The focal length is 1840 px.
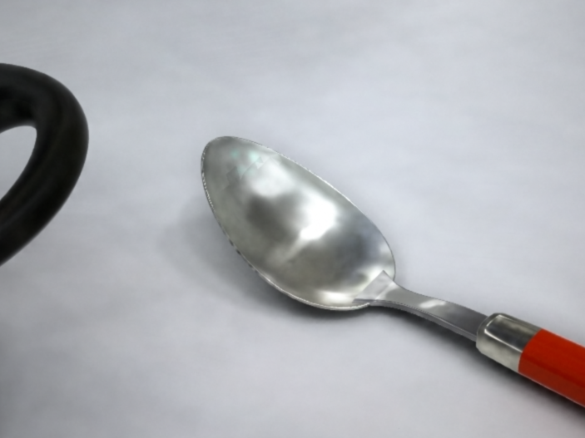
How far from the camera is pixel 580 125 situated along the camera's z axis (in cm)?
57.0

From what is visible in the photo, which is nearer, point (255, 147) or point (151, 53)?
point (255, 147)

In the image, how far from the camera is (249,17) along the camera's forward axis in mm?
616

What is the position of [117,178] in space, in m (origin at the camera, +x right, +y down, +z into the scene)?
(-0.052, -0.012, 0.548)

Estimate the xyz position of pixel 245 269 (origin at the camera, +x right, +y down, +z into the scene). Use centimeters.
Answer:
(-1.3, 1.4, 51.7)

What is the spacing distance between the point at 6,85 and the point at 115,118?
6.87 inches

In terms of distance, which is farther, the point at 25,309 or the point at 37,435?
the point at 25,309

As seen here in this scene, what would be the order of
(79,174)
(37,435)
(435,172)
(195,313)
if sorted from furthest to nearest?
(435,172) > (195,313) > (37,435) > (79,174)

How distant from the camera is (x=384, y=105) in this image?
1.895 feet

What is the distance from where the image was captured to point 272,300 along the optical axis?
0.507 metres

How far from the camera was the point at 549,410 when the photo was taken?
47.5 cm

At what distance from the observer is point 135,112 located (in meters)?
0.574

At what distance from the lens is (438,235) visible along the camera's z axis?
1.736ft

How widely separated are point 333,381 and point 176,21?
0.178 metres

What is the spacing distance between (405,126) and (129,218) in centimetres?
9.4

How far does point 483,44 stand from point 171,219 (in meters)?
0.134

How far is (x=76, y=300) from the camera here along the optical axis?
0.506 m

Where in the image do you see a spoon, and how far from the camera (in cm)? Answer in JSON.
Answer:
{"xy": [283, 239], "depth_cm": 51.6}
